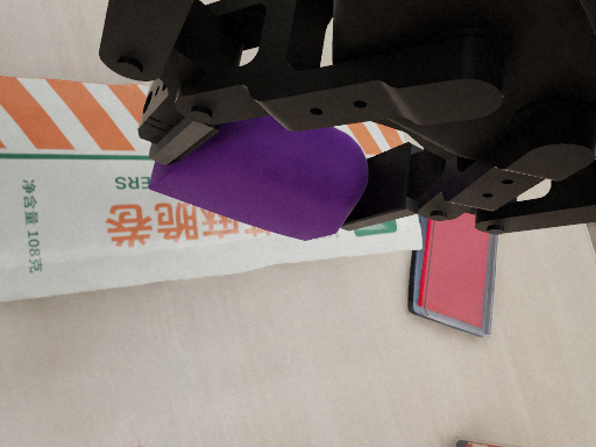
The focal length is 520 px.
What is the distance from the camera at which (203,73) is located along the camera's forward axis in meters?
0.109

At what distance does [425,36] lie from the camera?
0.082 metres

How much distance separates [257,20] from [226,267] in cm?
14.4

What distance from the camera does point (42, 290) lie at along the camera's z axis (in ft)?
0.646

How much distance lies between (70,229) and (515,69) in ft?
0.571

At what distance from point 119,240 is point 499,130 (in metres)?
0.159

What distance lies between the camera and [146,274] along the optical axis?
0.717 ft

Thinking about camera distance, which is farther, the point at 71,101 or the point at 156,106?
the point at 71,101

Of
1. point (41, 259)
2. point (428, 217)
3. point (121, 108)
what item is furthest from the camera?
point (121, 108)

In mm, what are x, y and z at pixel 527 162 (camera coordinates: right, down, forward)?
(44, -12, 98)

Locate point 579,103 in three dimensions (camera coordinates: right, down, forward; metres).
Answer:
(0.049, -0.021, 0.090)

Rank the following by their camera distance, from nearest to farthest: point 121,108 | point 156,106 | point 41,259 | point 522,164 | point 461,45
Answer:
1. point 461,45
2. point 522,164
3. point 156,106
4. point 41,259
5. point 121,108

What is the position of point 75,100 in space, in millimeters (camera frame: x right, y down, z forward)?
(-91, -50, 211)

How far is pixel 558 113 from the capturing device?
0.301 feet

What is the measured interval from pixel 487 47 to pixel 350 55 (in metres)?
0.023

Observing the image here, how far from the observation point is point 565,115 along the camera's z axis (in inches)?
3.59

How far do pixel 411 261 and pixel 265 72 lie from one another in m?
0.294

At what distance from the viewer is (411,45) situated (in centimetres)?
8.4

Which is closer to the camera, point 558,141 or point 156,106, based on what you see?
point 558,141

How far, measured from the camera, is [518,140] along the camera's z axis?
9.9 cm

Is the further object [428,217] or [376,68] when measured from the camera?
[428,217]

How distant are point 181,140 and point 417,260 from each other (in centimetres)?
26.9

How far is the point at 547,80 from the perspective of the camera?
3.44 inches
